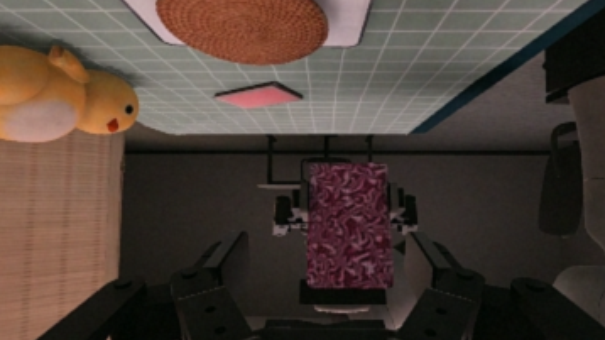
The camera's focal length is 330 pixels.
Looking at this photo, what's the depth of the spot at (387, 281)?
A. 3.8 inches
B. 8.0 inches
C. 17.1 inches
B
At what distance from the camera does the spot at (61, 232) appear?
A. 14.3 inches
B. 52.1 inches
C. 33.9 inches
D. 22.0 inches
C
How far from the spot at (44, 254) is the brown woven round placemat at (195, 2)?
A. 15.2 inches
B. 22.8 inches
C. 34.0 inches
C
